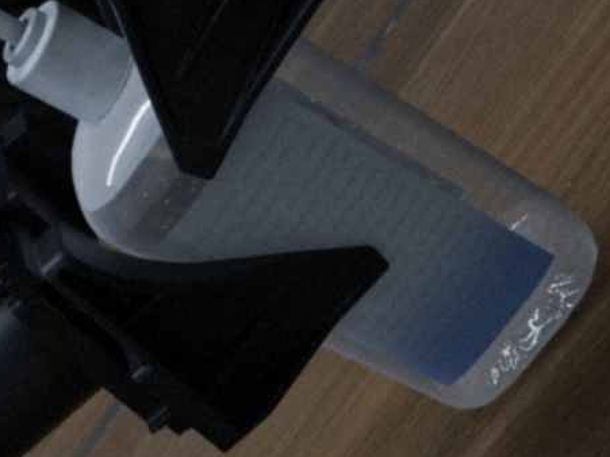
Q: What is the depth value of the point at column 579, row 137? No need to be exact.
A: 65 centimeters.
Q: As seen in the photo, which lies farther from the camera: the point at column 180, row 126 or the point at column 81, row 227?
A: The point at column 81, row 227.
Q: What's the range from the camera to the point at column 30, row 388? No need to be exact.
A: 43 centimeters.
